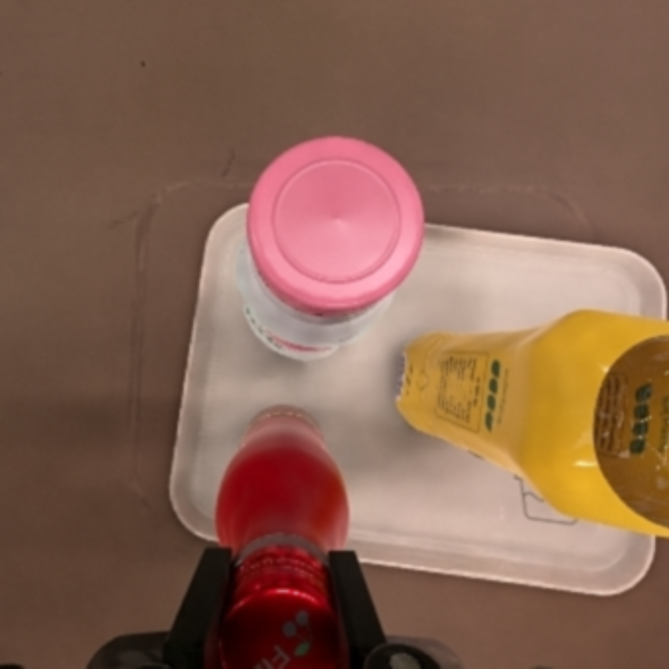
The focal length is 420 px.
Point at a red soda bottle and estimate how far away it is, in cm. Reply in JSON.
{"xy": [312, 504], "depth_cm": 12.7}
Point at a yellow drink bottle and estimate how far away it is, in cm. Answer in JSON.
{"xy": [521, 399], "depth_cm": 13.4}
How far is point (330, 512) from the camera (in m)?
0.131
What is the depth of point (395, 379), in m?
0.284
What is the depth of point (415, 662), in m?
0.063
